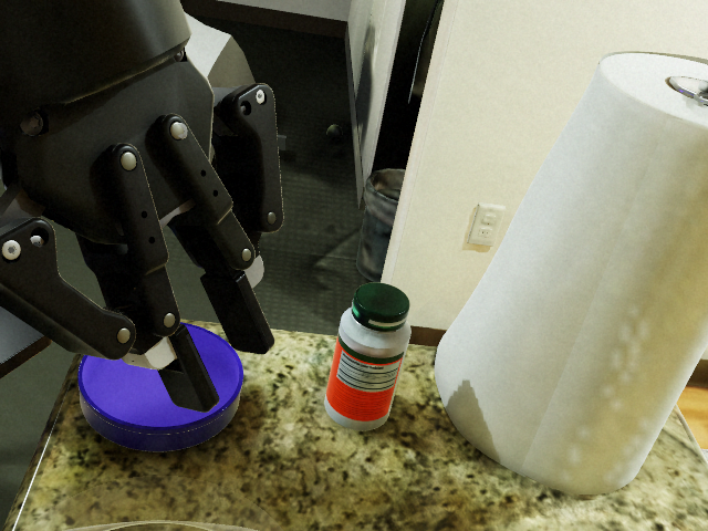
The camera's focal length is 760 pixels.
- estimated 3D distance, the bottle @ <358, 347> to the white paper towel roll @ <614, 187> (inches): 7.8
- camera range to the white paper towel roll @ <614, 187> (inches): 17.1
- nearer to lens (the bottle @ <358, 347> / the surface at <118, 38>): surface at <118, 38>
